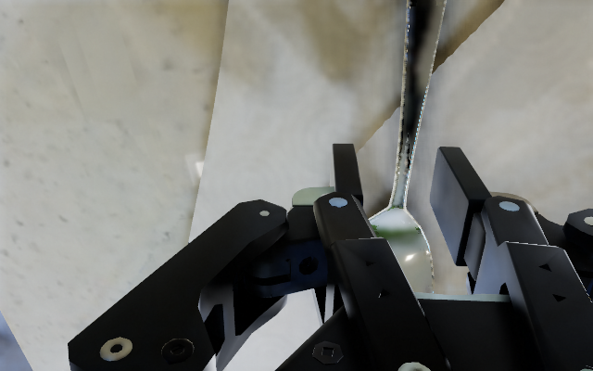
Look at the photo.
**Quick one: the surface at (480,356) nearer the lens than the surface at (396,105)?**
Yes.

**Not the pixel distance, the real one: how far is the surface at (41,263) from the surface at (153,140)?**
8.7 centimetres.

**Estimate the distance from the camera to the surface at (488,68).**
17.3 centimetres.

